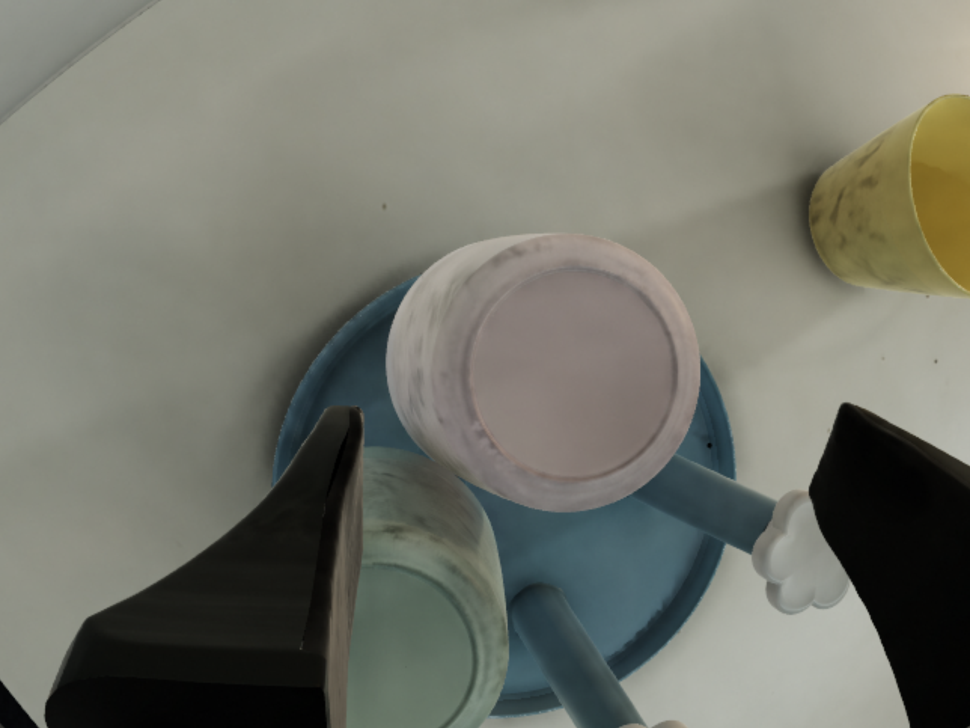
How far is the pink cup at [532, 388] displaced sideways from the gripper fingers (mm)? Just the number. Count right as positive.

-11

What's the planar correction from the current tool axis to the yellow cup at [875, 202] (mm)? Just the number. Positive means right and down.

137, -18

Gripper-to-point at [530, 296] alignment offset, please. (Unit: mm) Just the number. Count right and down as positive.

-11, -17

Advance the TCP 90 millimeters along its approach direction: would it remain short of the yellow cup at [875, 202]? Write 1 for yes and 0 for no.

1

How much more forward travel do the fingers need to be level with the pink cup at [532, 388] (mm)? Just the number.

22

